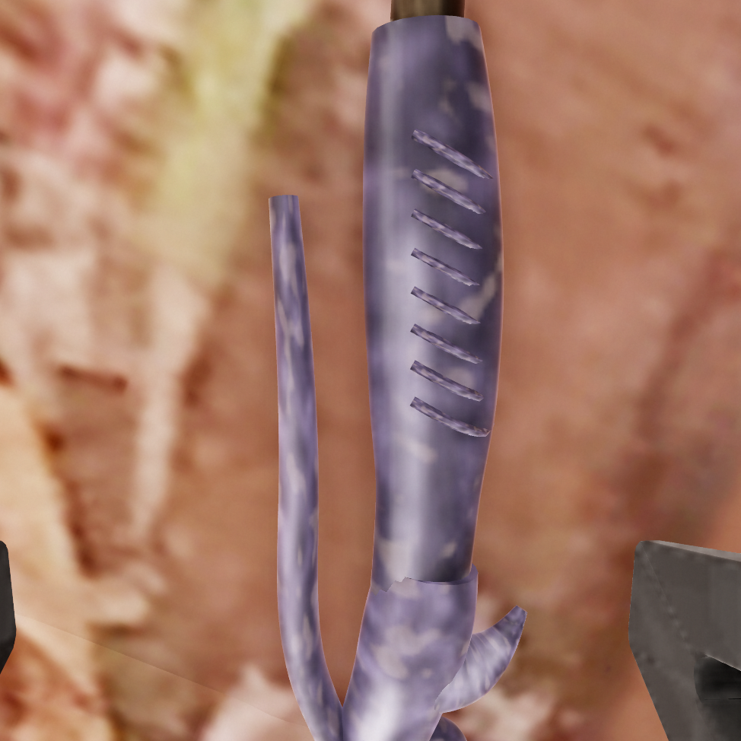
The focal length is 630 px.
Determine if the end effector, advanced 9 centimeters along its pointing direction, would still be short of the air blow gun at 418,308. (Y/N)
N
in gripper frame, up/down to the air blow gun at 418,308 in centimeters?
up: 3.0 centimeters
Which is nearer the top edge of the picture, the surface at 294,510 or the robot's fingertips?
the surface at 294,510
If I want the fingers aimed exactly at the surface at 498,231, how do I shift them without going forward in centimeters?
right: 3.3 centimeters, up: 4.5 centimeters
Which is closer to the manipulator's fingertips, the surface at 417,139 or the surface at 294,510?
the surface at 294,510
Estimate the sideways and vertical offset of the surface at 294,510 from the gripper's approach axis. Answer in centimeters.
left: 0.8 centimeters, down: 1.1 centimeters
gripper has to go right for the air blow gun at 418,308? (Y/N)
Y
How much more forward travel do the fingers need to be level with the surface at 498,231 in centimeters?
5.6 centimeters
